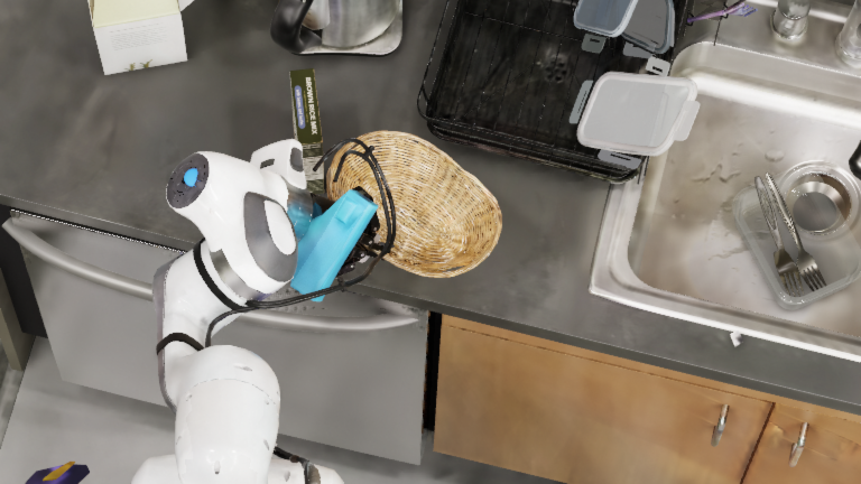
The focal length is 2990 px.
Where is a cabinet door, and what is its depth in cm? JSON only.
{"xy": [516, 420], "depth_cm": 432.1}
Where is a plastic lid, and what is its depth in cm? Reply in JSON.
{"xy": [639, 120], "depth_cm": 381.4}
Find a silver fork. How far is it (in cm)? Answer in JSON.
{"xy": [803, 258], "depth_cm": 401.1}
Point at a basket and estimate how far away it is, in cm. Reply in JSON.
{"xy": [456, 254], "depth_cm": 370.5}
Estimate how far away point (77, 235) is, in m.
3.96
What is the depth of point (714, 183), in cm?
406.7
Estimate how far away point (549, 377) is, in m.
4.10
